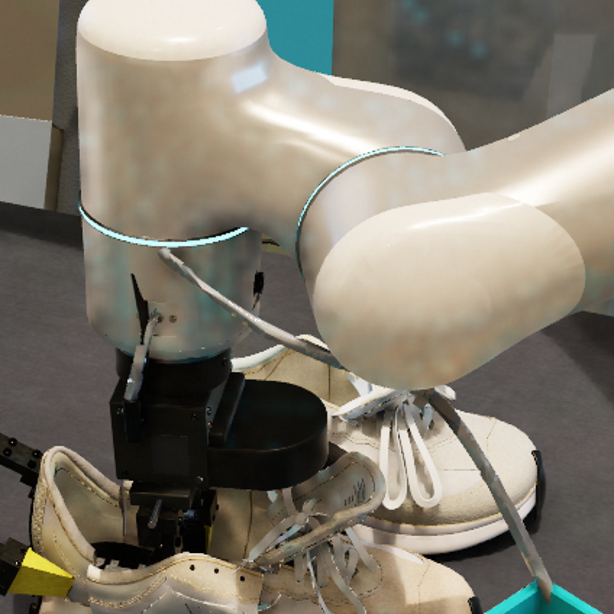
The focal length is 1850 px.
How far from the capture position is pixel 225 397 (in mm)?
1079

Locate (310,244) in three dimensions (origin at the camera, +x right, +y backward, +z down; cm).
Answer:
(0.2, -91.9, -3.1)

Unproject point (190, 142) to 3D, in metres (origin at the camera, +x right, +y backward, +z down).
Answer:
(-0.059, -0.940, -0.083)

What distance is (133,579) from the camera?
1094 millimetres

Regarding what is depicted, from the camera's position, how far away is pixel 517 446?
49.71 inches

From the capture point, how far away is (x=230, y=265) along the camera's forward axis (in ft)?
3.258

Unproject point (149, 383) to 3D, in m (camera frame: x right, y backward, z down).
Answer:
(-0.088, -1.037, 0.043)

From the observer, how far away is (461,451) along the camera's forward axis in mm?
1245

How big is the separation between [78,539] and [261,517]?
0.132m

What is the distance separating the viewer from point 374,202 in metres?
0.892

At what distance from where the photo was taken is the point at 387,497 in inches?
48.01

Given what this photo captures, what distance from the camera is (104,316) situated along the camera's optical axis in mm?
1013

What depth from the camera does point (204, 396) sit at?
3.427ft

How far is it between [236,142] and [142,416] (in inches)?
7.22
